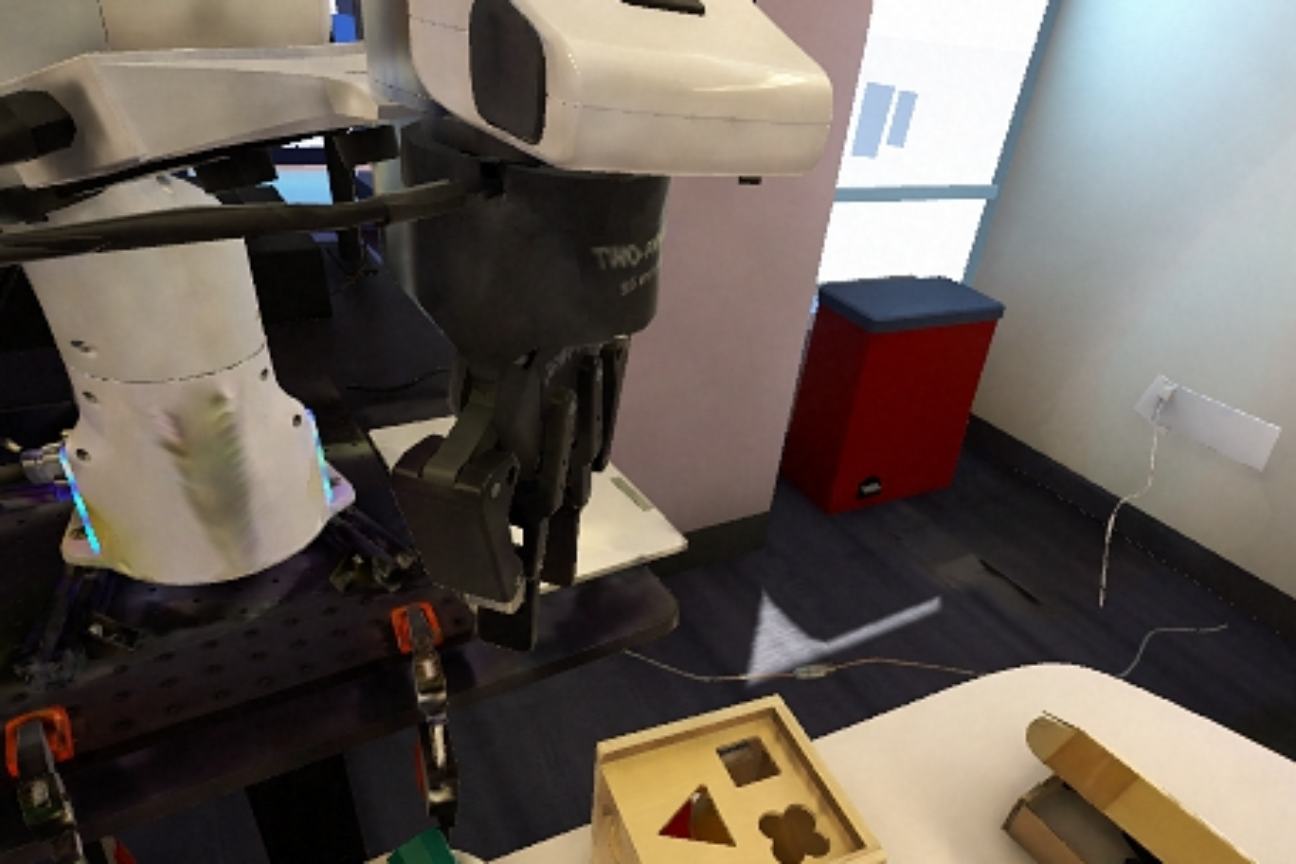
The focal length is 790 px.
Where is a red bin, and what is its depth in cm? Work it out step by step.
Location: (859, 345)
Edge pixels: (866, 505), (916, 278)
Size in pixels = sqrt((916 - 866)^2 + (505 - 278)^2) = 232 px
Real size ≈ 69.7 cm
Distance from the camera = focal length * real size / size in pixels = 790 * 69.7 / 232 = 237.3 cm
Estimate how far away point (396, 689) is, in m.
0.534
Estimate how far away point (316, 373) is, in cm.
89.4
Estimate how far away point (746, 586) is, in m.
2.105
